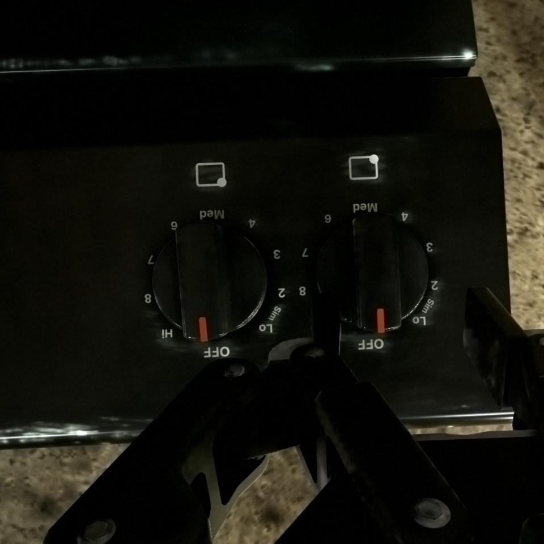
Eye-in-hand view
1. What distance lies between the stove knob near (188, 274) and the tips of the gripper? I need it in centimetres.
8.8 centimetres.
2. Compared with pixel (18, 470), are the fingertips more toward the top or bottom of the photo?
Top.
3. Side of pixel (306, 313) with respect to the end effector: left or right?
Left.
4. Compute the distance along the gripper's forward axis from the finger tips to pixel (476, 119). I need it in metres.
0.106 metres.
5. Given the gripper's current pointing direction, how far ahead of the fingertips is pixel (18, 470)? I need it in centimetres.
10.4 centimetres.
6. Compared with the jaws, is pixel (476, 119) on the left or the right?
Right.
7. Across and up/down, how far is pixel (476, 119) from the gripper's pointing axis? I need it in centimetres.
5.4 centimetres to the right and 5.5 centimetres up.
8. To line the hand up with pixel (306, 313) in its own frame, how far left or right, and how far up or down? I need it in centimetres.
3.0 centimetres to the left and 3.0 centimetres down.
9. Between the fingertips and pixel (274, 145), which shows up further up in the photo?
Pixel (274, 145).
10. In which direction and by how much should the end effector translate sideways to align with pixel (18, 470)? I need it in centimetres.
20.4 centimetres to the left.
